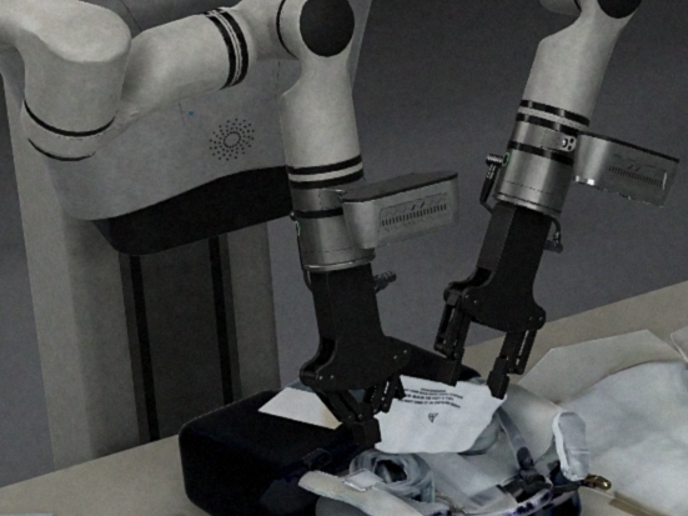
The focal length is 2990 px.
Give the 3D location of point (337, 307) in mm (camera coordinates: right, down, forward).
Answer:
(-5, 38, 2301)

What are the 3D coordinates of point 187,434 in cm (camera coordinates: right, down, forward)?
(-12.7, 14.4, 243.8)

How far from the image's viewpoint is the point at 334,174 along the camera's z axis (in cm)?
227.1

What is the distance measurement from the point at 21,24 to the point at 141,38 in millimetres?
97

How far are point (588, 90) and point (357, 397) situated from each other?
1.052 feet

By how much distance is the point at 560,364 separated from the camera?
2618 millimetres

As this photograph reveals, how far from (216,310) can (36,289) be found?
0.182 metres

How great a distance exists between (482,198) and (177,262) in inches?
14.67

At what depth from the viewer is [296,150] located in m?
2.274

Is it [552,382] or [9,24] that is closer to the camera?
[9,24]

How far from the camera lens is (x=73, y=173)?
244.5 cm

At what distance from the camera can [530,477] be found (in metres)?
2.344

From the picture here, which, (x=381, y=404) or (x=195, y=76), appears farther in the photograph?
(x=381, y=404)

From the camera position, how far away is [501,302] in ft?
7.819

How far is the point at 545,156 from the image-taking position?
2.368m

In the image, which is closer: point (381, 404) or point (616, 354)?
point (381, 404)

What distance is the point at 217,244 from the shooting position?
8.862ft
